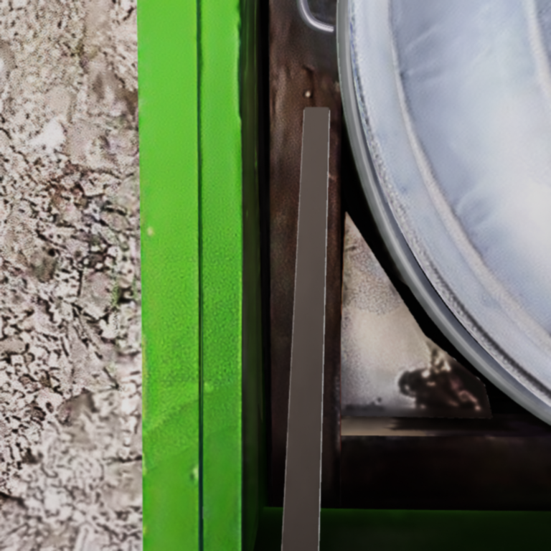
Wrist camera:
In this image, which is closer: the stained triangular slab at x=376, y=325 or the point at x=196, y=330? Reply in plain English. The point at x=196, y=330 sits closer.
In this image, which is closer: the point at x=366, y=417 or the point at x=249, y=228? Reply in plain English. The point at x=249, y=228 sits closer.
In this image, which is closer: the point at x=181, y=99 or the point at x=444, y=88? Reply in plain English. The point at x=444, y=88 sits closer.
In this image, which is closer: the point at x=303, y=204 or the point at x=262, y=22? Reply in plain English. The point at x=303, y=204 sits closer.
